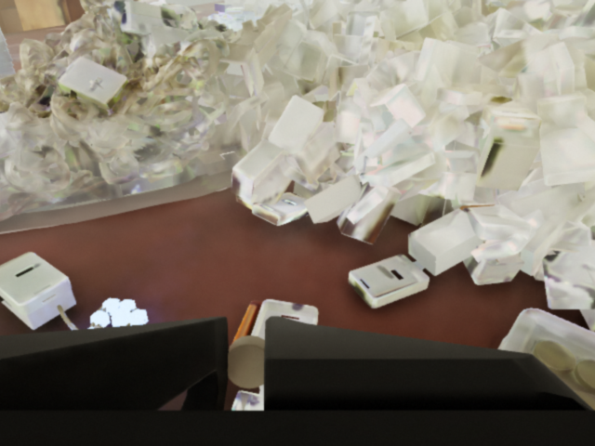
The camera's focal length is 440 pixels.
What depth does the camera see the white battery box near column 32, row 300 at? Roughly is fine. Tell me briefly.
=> I'd say 6 inches.
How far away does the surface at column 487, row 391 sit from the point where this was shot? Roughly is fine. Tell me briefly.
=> It's roughly 1 inch from the lens.
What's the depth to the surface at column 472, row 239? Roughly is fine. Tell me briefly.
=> Maybe 7 inches.
